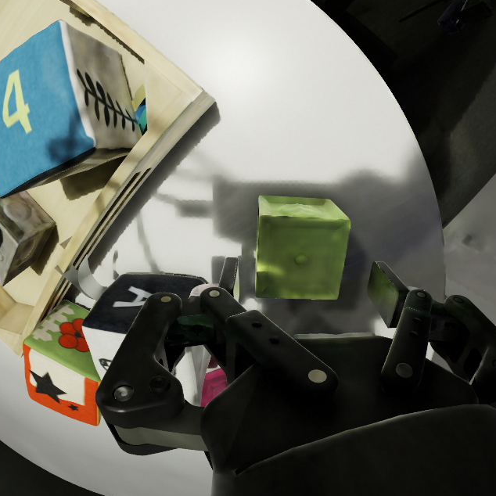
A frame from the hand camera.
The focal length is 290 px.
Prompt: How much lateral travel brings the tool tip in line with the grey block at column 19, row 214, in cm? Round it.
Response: left 22

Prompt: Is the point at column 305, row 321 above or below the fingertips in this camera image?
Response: below

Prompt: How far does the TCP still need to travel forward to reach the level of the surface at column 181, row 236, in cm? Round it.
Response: 6

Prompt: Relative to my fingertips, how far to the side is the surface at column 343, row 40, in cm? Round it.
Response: right 4

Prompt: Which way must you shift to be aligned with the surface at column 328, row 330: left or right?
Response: right

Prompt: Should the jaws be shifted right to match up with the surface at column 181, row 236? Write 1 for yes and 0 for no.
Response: 0

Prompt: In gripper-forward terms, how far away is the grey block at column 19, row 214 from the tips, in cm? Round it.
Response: 3

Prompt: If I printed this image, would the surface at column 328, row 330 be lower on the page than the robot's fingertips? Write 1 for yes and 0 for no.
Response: 1

